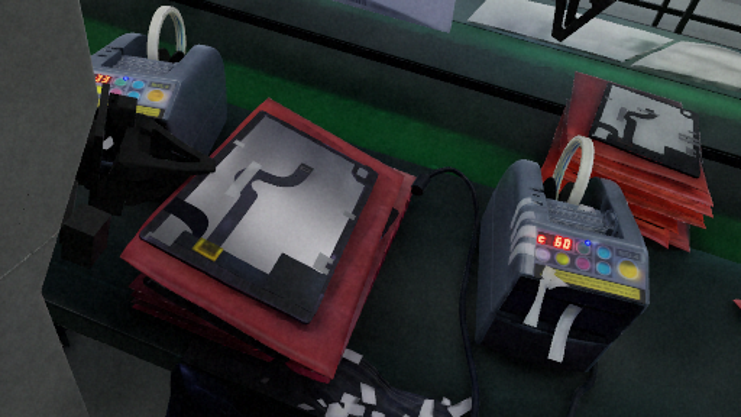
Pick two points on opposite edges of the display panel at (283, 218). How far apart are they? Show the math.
Real size ≈ 14.8 cm
Endpoints: (201, 174), (342, 250)
Size in the image = √((342 - 201)² + (250 - 174)²) = 160 px
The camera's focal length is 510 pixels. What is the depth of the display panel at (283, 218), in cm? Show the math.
Depth = focal length × real size / size in the image = 510 × 14.8 / 160 = 47.2 cm
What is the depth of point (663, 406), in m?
0.487
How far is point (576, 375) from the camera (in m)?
0.498
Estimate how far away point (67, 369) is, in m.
0.286
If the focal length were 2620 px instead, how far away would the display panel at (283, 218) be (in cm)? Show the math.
Depth = focal length × real size / size in the image = 2620 × 14.8 / 160 = 242.3 cm
